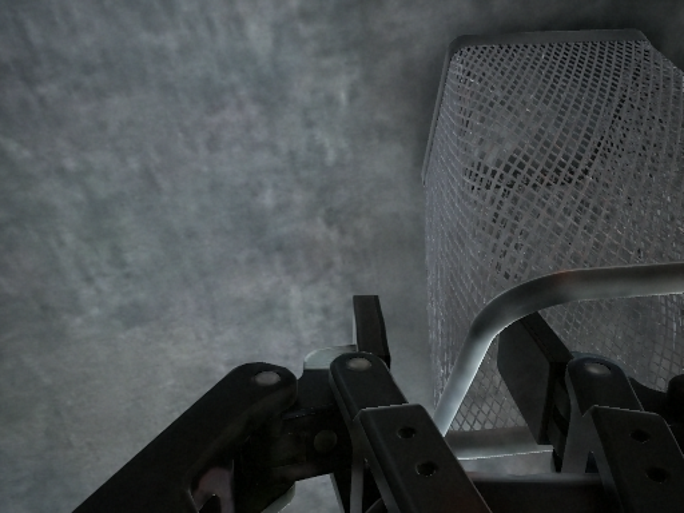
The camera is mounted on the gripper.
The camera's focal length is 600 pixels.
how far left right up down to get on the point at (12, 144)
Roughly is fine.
13 centimeters to the left, 5 centimeters up

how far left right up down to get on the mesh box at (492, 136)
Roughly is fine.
3 centimeters to the right, 4 centimeters up

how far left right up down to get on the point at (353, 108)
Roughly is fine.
2 centimeters to the left, 6 centimeters up

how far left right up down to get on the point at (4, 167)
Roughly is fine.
14 centimeters to the left, 4 centimeters up

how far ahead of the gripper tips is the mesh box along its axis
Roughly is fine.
8 centimeters

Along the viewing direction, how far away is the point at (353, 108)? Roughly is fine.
21 centimeters

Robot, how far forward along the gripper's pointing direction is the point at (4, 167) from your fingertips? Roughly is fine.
5 centimeters

